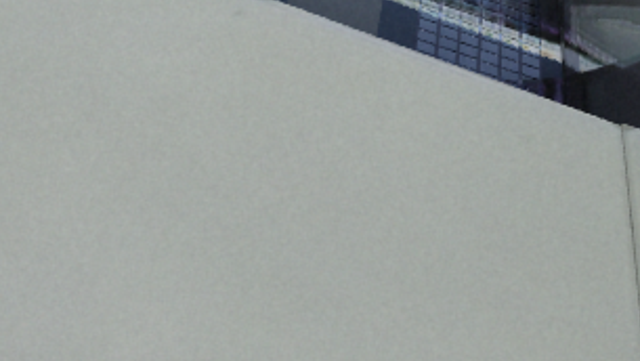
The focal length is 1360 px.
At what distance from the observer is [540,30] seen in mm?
1190

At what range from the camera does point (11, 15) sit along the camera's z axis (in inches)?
24.30

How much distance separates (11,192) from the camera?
0.520m

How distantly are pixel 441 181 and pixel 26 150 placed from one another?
19.0cm

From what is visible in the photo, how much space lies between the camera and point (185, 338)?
1.592 feet

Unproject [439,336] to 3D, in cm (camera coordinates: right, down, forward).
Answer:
(4.7, 6.1, 53.1)

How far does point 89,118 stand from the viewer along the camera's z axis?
573 millimetres

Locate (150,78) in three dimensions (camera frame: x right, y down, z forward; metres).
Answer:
(-0.077, -0.046, 0.612)

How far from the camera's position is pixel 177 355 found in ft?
1.566

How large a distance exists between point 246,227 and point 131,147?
2.43 inches

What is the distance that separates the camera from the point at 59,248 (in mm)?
503

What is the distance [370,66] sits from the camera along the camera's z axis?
26.87 inches

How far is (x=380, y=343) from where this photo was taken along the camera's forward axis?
0.517 m

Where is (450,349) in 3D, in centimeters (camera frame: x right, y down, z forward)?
(5.0, 6.6, 52.7)
